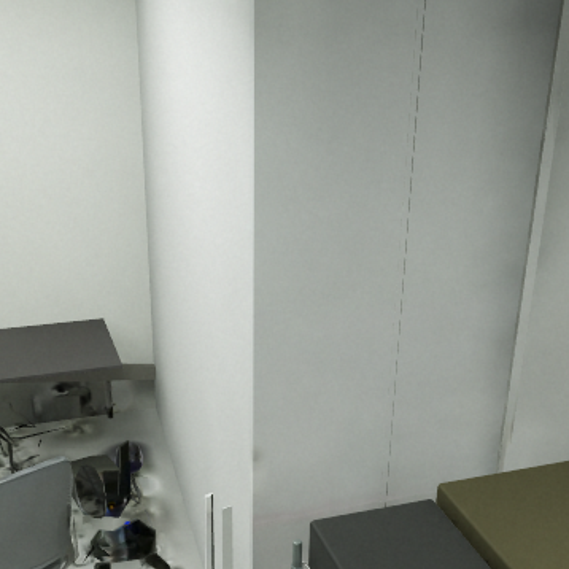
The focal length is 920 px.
**Question:** Find the depth of the point at (383, 196). No need to be exact. Say it as you would aloud.
**Answer:** Two hundred seventy-eight centimetres.

**Question:** Which is nearest the camera out of the point at (441, 181) and the point at (550, 453)?
**Answer:** The point at (441, 181).

**Question:** The point at (315, 181) — depth? No need to be exact. Say it as you would aloud.
**Answer:** Two hundred seventy-one centimetres.

**Question:** Calculate the distance from the point at (458, 278) to the point at (441, 181). No need to be exact. Say it as you would aloud.
**Answer:** Thirty-three centimetres.

**Question:** How far from the camera would you say the point at (458, 278) is? No need to be exact. Say it as you would aloud.
**Answer:** Two hundred ninety-four centimetres.

**Question:** How far off is the point at (522, 367) from whoever took this picture? No need to be exact. Say it as you would aloud.
**Answer:** Three hundred twelve centimetres.

**Question:** Can you tell if the point at (390, 366) is more than 500 centimetres away from the camera? Answer yes or no.
**Answer:** No.

